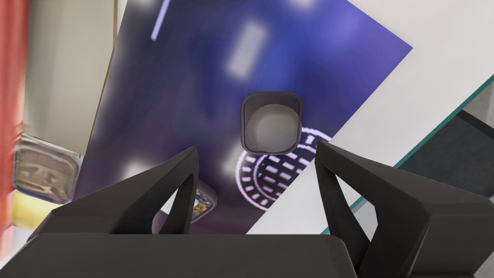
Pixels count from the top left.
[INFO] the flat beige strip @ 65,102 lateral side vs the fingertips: Left
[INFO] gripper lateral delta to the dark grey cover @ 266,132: Right 6 mm
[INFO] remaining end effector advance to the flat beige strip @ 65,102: 26 mm
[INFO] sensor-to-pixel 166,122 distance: 155 mm
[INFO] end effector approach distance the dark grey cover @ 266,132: 21 mm
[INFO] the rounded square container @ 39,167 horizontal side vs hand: Left
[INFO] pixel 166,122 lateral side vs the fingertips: Left
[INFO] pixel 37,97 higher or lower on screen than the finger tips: Higher
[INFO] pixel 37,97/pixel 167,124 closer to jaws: Pixel 167,124
